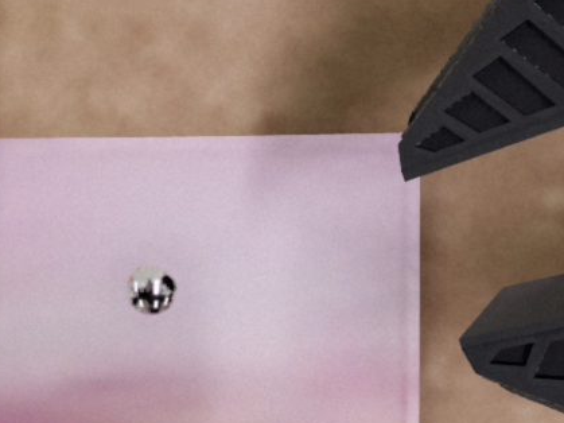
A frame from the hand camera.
Distance from camera to the silver thumbtack at x=159, y=284: does it exceed 0.077 m? (Y/N) -> Y.
How far would I have to move to get from the silver thumbtack at x=159, y=284 to point x=158, y=100 in a straight line (m)? -> Around 0.036 m.
Please report the distance between the lens and point x=377, y=6. Report lengths in m. -> Around 0.173 m.
Please report the distance between the lens and point x=158, y=100. Report lengths in m. -> Around 0.168 m.
Estimate the distance from the camera to point x=147, y=239. Report lengths in m. -> Around 0.167 m.
